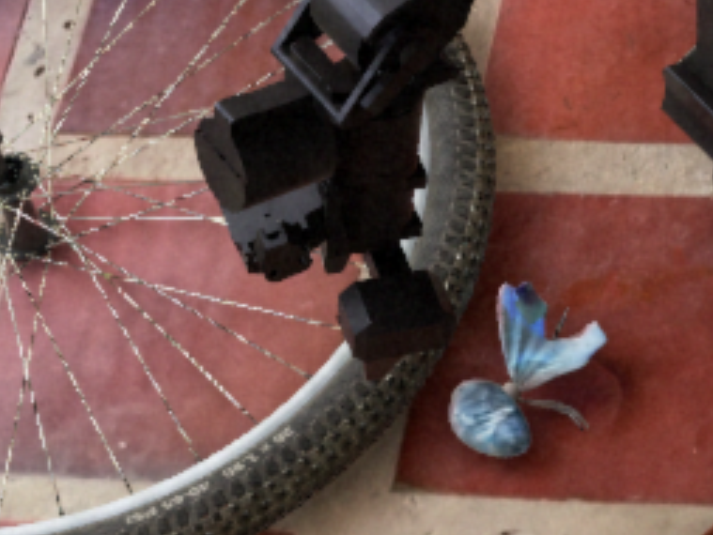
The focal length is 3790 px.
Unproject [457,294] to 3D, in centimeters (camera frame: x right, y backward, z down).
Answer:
(6.5, -243.6, 1.7)

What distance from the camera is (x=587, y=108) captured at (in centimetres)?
255.9

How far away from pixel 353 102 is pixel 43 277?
0.507 m

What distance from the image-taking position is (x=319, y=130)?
83.60 inches

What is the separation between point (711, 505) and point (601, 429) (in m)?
0.095

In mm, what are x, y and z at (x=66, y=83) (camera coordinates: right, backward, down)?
(-204, -2672, -130)

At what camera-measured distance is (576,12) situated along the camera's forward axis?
2616mm

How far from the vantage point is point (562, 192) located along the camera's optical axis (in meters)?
2.517

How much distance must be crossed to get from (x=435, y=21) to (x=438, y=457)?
395 mm

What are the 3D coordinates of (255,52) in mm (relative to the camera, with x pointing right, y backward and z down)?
(-71, -2654, -151)

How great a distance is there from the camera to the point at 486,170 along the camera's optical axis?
2494 millimetres

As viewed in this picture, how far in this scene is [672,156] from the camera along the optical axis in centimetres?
251.7

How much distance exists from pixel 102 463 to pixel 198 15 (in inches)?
15.23

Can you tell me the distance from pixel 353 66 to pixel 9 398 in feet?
1.507

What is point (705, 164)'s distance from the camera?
2.507 meters

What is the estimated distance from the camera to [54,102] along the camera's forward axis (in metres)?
2.580

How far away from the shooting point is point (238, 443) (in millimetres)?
2387
